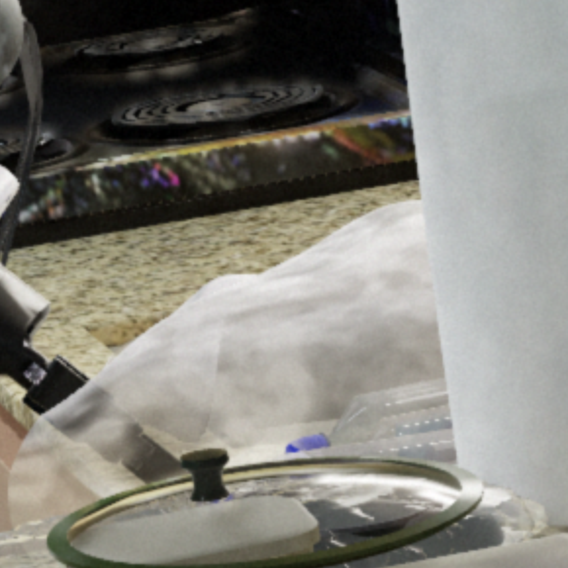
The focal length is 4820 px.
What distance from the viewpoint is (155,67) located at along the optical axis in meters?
4.55

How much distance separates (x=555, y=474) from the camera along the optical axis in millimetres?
2324

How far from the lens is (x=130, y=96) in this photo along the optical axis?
439.8 centimetres

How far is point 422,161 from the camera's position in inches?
92.26

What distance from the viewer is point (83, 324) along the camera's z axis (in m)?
3.64

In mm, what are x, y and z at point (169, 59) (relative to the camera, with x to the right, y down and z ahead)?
(-112, -220, 4718)

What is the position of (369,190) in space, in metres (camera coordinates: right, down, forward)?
(0.072, -0.078, 4.059)

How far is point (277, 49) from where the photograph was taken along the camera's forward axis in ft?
14.99

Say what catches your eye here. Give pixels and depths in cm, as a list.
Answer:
- glass pot lid (288, 516): 209.9 cm

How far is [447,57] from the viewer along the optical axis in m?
2.30

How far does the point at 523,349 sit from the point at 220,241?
1.61 m

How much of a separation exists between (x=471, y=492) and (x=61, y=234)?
191.4 centimetres

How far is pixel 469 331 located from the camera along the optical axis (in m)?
2.34
